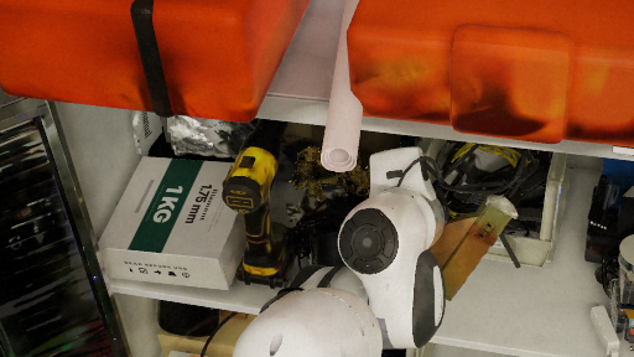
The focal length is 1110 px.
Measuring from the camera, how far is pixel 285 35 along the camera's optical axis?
1308mm

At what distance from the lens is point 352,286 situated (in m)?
1.253

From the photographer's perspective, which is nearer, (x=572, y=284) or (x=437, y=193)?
(x=437, y=193)

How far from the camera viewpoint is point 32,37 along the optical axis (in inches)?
48.51

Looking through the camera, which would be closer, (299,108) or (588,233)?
(299,108)

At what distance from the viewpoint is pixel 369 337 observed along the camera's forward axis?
1.017m

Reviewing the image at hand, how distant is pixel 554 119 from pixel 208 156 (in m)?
0.733

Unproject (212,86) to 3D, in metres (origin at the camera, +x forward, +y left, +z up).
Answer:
(1.211, 0.114, 0.101)

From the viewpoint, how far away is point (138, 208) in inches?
66.13

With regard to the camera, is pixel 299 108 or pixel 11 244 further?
pixel 11 244

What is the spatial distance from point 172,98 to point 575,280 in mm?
691

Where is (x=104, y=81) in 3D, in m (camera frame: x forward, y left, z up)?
(1.249, 0.239, 0.109)

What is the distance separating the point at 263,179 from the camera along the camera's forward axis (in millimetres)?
1507

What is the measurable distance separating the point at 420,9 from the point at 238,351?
433 mm

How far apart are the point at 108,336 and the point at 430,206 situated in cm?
63.7

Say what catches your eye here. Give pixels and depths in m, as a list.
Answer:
- yellow black power drill (271, 247): 1.616 m

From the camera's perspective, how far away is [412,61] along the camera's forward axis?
1.161 meters

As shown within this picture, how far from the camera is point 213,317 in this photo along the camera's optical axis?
189.5cm
